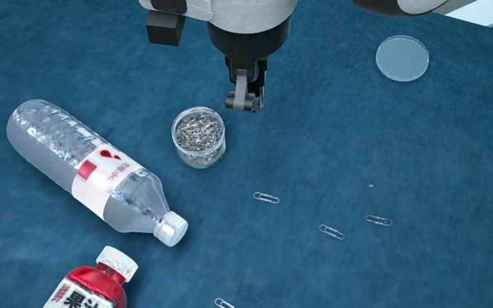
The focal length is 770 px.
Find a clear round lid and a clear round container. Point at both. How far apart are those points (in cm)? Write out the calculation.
Clear round lid: at (407, 56), depth ≈ 91.3 cm
Clear round container: at (211, 153), depth ≈ 83.0 cm
Gap in the image plane ≈ 25.7 cm
Depth gap = 91.3 − 83.0 = 8.3 cm
Total distance = √(gap in the image plane² + depth gap²) = √(25.7² + 8.3²) = 27.0 cm
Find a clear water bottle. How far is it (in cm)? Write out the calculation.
Position in the image: (142, 192)
Opposite edges: (14, 110), (159, 220)
Size in the image = √((159 − 14)² + (220 − 110)²) = 182 px
Physical size ≈ 20.1 cm
Distance = focal length × physical size ÷ size in the image = 770 × 20.1 ÷ 182 = 85.0 cm
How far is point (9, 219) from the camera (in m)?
0.834
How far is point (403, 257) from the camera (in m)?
0.801
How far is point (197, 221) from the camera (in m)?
0.826
